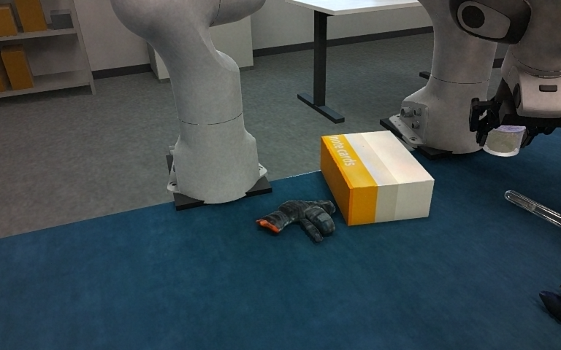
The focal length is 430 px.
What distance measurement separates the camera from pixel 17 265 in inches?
24.19

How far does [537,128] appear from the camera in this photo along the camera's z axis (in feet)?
2.27

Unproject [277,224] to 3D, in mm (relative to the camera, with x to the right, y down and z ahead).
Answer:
(-5, 77, 652)

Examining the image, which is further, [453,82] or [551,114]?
[453,82]

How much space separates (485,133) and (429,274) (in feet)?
0.95

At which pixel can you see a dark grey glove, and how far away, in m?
(307,211), 0.670 m

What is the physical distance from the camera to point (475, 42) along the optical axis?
0.76m

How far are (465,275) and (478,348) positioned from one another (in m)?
0.12

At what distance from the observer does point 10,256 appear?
63.2 centimetres

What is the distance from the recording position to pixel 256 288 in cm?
55.9

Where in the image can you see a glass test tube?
(548, 213)

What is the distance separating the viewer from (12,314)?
20.97 inches

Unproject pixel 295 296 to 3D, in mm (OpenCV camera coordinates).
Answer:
(19, 156, 545)

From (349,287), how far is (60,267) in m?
0.41

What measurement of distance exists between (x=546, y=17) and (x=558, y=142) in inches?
19.94

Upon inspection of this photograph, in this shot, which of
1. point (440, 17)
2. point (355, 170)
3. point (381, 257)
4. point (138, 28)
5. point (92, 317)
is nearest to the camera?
point (92, 317)

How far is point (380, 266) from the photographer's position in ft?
1.93

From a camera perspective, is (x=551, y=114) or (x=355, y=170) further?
(x=355, y=170)

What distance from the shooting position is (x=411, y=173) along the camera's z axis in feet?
2.19
